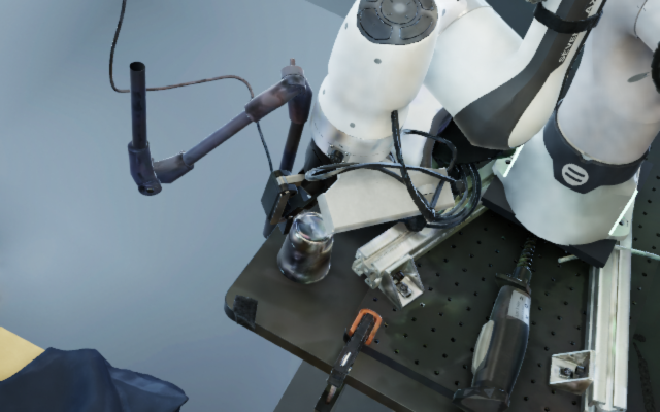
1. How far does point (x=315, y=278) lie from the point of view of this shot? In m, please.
1.160m
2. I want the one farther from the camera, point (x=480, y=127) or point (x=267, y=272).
point (x=267, y=272)
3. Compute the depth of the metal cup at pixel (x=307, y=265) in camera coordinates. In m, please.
1.137m
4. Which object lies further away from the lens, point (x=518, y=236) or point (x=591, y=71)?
point (x=518, y=236)
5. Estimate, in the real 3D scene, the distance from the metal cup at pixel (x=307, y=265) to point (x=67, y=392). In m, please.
0.311m
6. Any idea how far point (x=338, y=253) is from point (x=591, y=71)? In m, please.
0.370m
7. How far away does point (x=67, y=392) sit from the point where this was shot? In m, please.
1.121m
